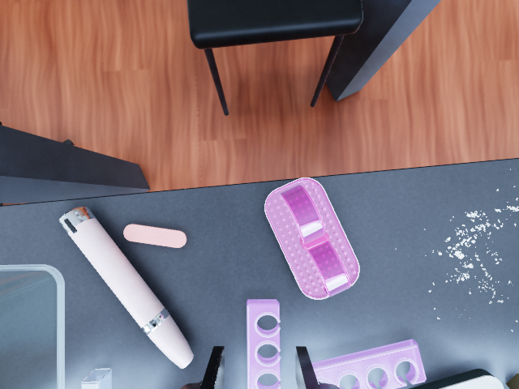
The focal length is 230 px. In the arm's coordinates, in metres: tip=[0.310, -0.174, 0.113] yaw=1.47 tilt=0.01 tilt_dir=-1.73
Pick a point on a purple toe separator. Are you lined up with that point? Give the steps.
Purple toe separator: pixel (272, 309)
Going straight down, the gripper lands at: (260, 339)
Error right in the picture ≈ 0.008 m
Error up in the picture ≈ 0.022 m
Picture right, in the arm's axes = (cos(yaw), sin(yaw)) = (cos(1.47), sin(1.47)) = (0.101, 0.995)
Picture up, in the arm's axes = (-sin(yaw), cos(yaw)) = (-0.995, 0.101)
Move = error right · picture right + error up · picture up = 0.008 · (0.101, 0.995) + 0.022 · (-0.995, 0.101) = (-0.021, 0.010) m
Goal = tip + move = (0.310, -0.174) + (-0.021, 0.010) = (0.289, -0.164) m
Length of the move = √((-0.021)² + 0.010²) = 0.023 m
Lined up (within 0.02 m)? 0.023 ≥ 0.02, so no
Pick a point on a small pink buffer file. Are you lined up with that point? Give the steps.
Small pink buffer file: pixel (155, 239)
Going straight down, the gripper lands at: (260, 339)
Error right in the picture ≈ -0.082 m
Error up in the picture ≈ 0.071 m
Picture right, in the arm's axes = (cos(yaw), sin(yaw)) = (cos(1.47), sin(1.47)) = (0.101, 0.995)
Picture up, in the arm's axes = (-sin(yaw), cos(yaw)) = (-0.995, 0.101)
Move = error right · picture right + error up · picture up = -0.082 · (0.101, 0.995) + 0.071 · (-0.995, 0.101) = (-0.079, -0.074) m
Goal = tip + move = (0.310, -0.174) + (-0.079, -0.074) = (0.231, -0.248) m
Length of the move = √((-0.079)² + (-0.074)²) = 0.108 m
Lined up (within 0.02 m)? 0.108 ≥ 0.02, so no
